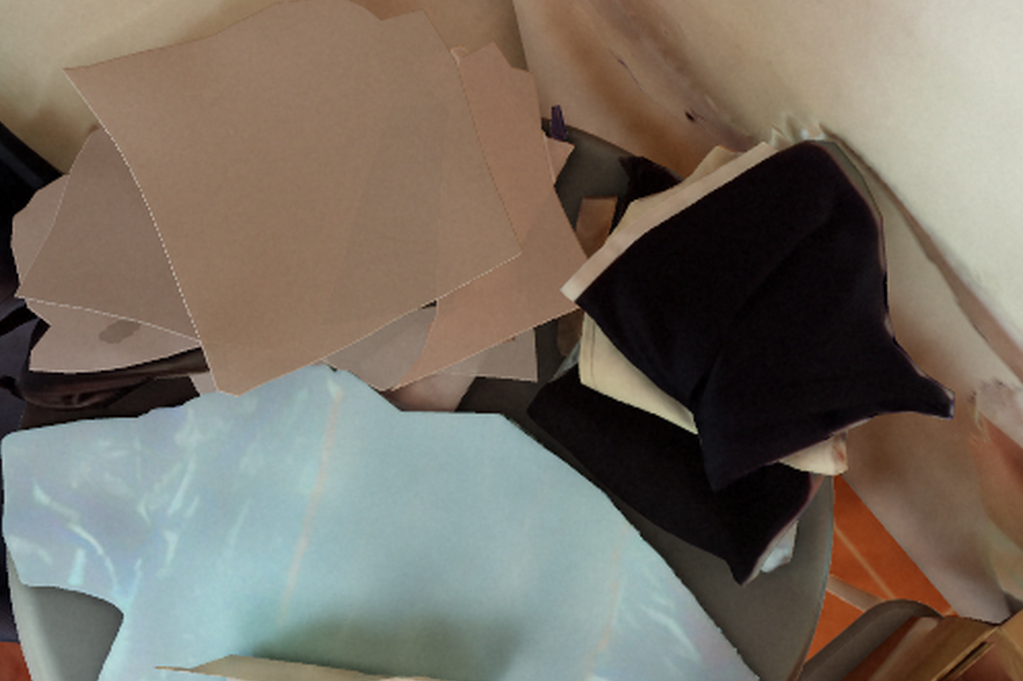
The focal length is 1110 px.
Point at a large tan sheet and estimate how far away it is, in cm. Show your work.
Pixel: (283, 136)
Edges: (158, 230), (462, 83)
Size in the image = √((462 - 158)² + (230 - 83)²) = 338 px
Actual size ≈ 29.0 cm
Depth = focal length · actual size / size in the image = 1110 · 29.0 / 338 = 95.2 cm
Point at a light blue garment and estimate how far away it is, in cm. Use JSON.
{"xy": [530, 616], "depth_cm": 91.5}
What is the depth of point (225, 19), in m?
1.051
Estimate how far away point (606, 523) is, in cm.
92.6
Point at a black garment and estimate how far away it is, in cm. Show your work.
Pixel: (764, 324)
Edges: (708, 193), (810, 446)
Size in the image = √((810 - 708)² + (446 - 193)²) = 273 px
Actual size ≈ 20.0 cm
Depth = focal length · actual size / size in the image = 1110 · 20.0 / 273 = 81.3 cm
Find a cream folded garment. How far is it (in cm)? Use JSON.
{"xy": [608, 377], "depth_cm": 85.5}
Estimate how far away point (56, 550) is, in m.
0.939
